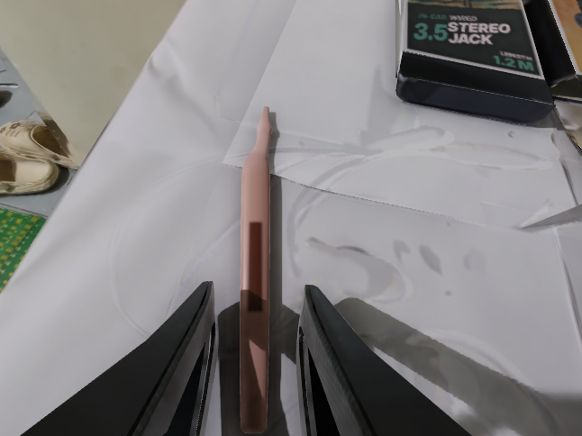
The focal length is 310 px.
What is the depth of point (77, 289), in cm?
10.9
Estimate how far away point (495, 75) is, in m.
0.148
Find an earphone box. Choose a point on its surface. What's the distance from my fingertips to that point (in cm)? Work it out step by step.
Where the fingertips would meet: pixel (256, 301), depth ≈ 9.8 cm
Earphone box: pixel (442, 7), depth ≈ 16.9 cm
Ahead = object depth − fingertip depth = 16.9 − 9.8 = 7.1 cm
Right of the fingertips ≈ 10.1 cm
Down from the fingertips ≈ -13.6 cm
Straight-line distance = √(ahead² + right² + down²) = √(7.1² + 10.1² + (-13.6)²) = 18.4 cm
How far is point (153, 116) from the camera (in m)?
0.149
